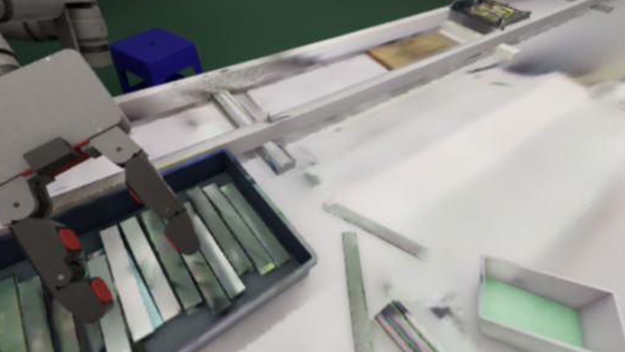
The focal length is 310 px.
The open bin at x=547, y=323 or the point at x=331, y=169: which one is farther away from the camera? Answer in a sentence.
From the camera's viewpoint, the farther of the open bin at x=547, y=323 and the point at x=331, y=169 is the point at x=331, y=169.
What's the distance to the circuit board panel at x=493, y=11 from the camera position (cm)? Answer in a sentence.
The camera depth at the circuit board panel at x=493, y=11 is 113 cm.
Camera distance of the rail at x=319, y=113 (cm)? Answer in a sentence.
In this image, the depth of the rail at x=319, y=113 is roughly 68 cm.
Work out how far the white bar at x=123, y=278 is from the open bin at x=547, y=323. Use cm. Answer in a sentence.
The straight-line distance between the white bar at x=123, y=278 and the open bin at x=547, y=323 is 61 cm.
Compute the depth of the white bar at x=123, y=278 in camera coordinates. Use cm. Answer in a sentence.
From the lens, the white bar at x=123, y=278 is about 42 cm away.
